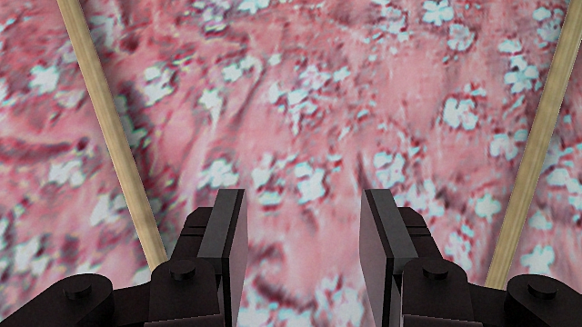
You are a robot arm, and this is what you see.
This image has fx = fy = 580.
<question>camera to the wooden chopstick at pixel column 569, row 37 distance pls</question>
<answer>20.6 centimeters</answer>
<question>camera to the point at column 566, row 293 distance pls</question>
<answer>10.4 centimeters</answer>
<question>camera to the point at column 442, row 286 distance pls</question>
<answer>10.7 centimeters</answer>
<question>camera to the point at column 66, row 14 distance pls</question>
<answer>20.8 centimeters</answer>
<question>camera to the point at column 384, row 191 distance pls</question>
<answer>14.8 centimeters</answer>
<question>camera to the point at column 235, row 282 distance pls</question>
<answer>13.1 centimeters</answer>
